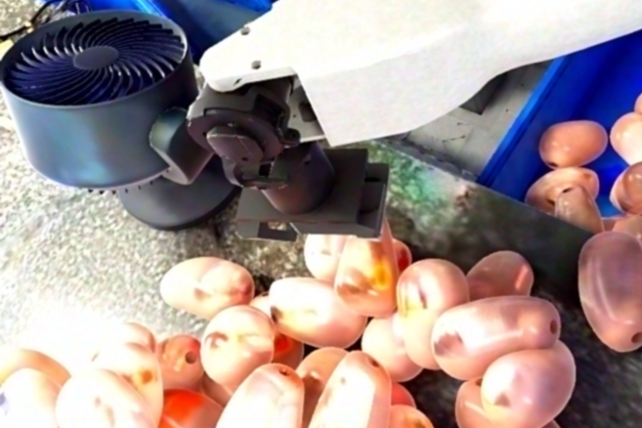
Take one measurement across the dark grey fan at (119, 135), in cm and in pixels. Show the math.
Actual size ≈ 27.3 cm
Edges: (76, 14), (153, 228)
Apparent size = √((153 - 76)² + (228 - 14)²) = 227 px
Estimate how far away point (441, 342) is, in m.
0.702
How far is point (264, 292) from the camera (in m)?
0.872
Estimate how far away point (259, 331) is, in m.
0.738
